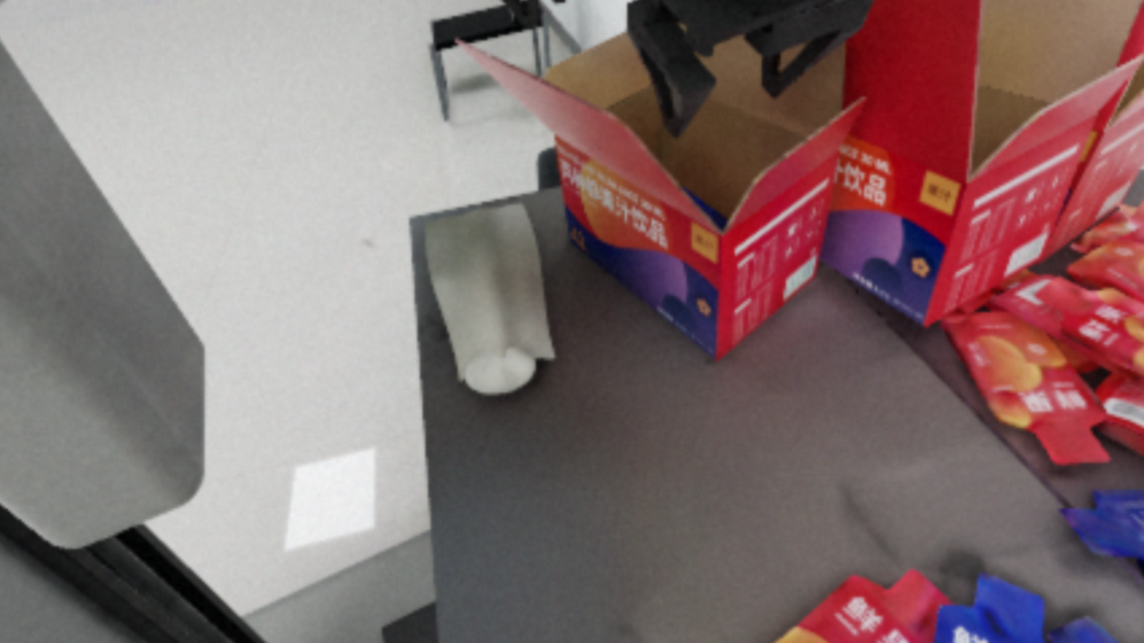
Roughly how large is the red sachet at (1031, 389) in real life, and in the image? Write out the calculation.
True size ≈ 13.7 cm
Endpoints: (971, 314), (1091, 462)
Size in the image = √((1091 - 971)² + (462 - 314)²) = 191 px
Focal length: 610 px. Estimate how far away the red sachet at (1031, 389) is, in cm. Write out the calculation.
Distance = focal length × true size / size in the image = 610 × 13.7 / 191 = 43.8 cm
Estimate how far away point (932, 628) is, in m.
0.338
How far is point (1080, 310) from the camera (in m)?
0.465
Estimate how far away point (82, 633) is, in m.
0.460
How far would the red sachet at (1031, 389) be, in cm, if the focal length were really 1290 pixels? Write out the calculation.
Distance = focal length × true size / size in the image = 1290 × 13.7 / 191 = 92.5 cm
